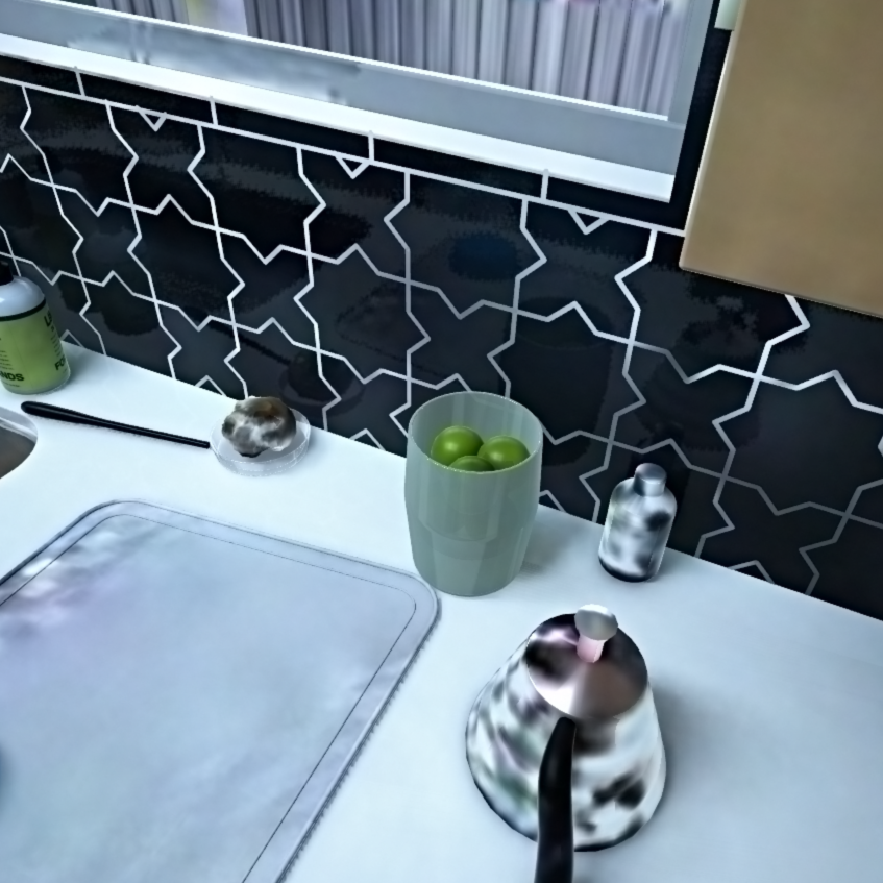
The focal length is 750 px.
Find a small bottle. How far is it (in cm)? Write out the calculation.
Position in the image: (633, 516)
Edges: (606, 514), (670, 530)
Apparent size = √((670 − 606)² + (530 − 514)²) = 66 px
Physical size ≈ 5.9 cm
Depth = focal length × physical size / apparent size = 750 × 5.9 / 66 = 67.0 cm
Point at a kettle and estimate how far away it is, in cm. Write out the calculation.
Position in the image: (577, 788)
Edges: (521, 643), (618, 844)
Apparent size = √((618 − 521)² + (844 − 643)²) = 223 px
Physical size ≈ 15.6 cm
Depth = focal length × physical size / apparent size = 750 × 15.6 / 223 = 52.5 cm
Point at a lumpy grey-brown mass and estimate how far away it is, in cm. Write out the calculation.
Position in the image: (264, 416)
Edges: (222, 434), (294, 416)
Apparent size = √((294 − 222)² + (434 − 416)²) = 74 px
Physical size ≈ 7.6 cm
Depth = focal length × physical size / apparent size = 750 × 7.6 / 74 = 77.0 cm
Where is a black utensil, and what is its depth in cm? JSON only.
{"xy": [70, 414], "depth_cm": 82.8}
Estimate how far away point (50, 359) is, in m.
0.859
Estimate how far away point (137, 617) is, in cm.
64.1
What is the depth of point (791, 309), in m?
0.572
